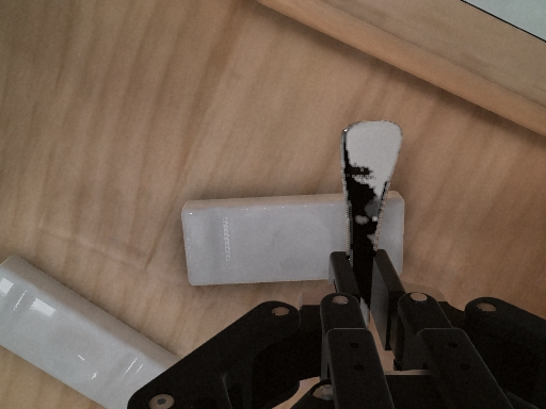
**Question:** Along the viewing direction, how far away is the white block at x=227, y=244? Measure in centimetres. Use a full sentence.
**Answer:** The z-distance from the camera to the white block at x=227, y=244 is 24.1 centimetres.

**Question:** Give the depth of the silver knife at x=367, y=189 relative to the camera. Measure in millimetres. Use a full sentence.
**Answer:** Relative to the camera, the silver knife at x=367, y=189 sits at a depth of 187 millimetres.

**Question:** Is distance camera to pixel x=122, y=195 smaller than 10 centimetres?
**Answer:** No

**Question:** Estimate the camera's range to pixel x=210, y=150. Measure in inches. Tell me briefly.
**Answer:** Pixel x=210, y=150 is at a depth of 9.6 inches.

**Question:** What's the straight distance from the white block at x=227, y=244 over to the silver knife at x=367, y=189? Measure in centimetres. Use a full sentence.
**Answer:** Measured in 3D, the distance from the white block at x=227, y=244 to the silver knife at x=367, y=189 is 7.9 centimetres.

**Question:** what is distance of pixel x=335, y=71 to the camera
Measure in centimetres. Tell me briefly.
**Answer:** Along the camera's viewing axis, pixel x=335, y=71 is 23.7 centimetres out.

